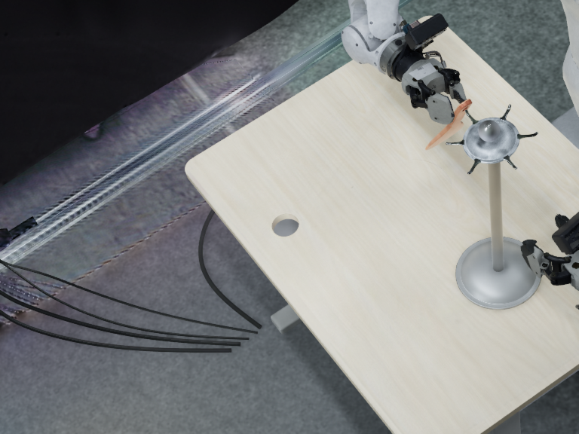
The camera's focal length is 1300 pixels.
distance from the silver metal utensil stand at pixel (480, 273) to the point at (405, 427) is roughly 1.0 ft
The depth of the point at (310, 313) is 7.6 ft.
The silver metal utensil stand at pixel (480, 273) sits 7.5 ft from the camera.
Relative to the camera, the brown wooden rice paddle at pixel (459, 114) sits at a depth of 7.0 ft.
Relative to the camera, the point at (280, 121) sits at a depth of 8.4 ft.
The distance between the lens and the point at (405, 356) is 7.3 ft.
